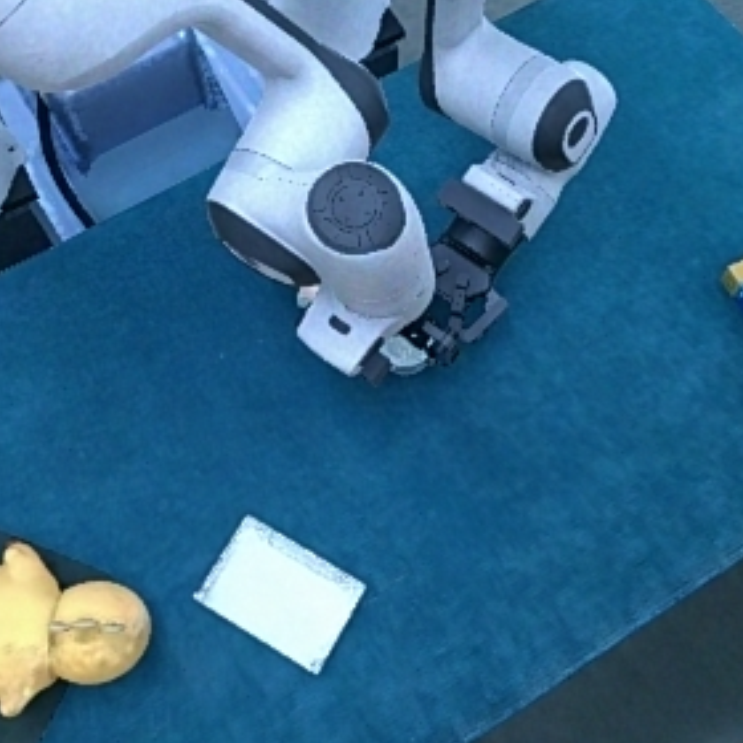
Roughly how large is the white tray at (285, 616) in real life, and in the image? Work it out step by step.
Real size ≈ 14.4 cm
Edge pixels: (220, 555), (341, 630)
Apparent size = sqrt((341 - 220)^2 + (630 - 555)^2) = 142 px
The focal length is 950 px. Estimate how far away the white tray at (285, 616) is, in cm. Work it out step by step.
Depth = focal length * real size / apparent size = 950 * 14.4 / 142 = 96.3 cm
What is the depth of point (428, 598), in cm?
94.5
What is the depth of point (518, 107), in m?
0.894
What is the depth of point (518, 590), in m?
0.947
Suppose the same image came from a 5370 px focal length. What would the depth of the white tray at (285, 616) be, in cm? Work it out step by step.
Depth = focal length * real size / apparent size = 5370 * 14.4 / 142 = 544.6 cm
